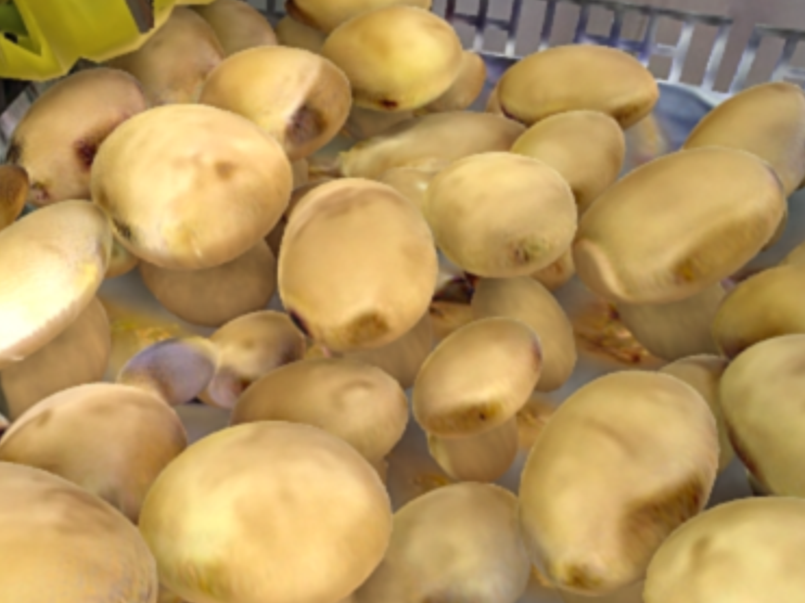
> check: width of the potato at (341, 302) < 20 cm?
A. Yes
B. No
A
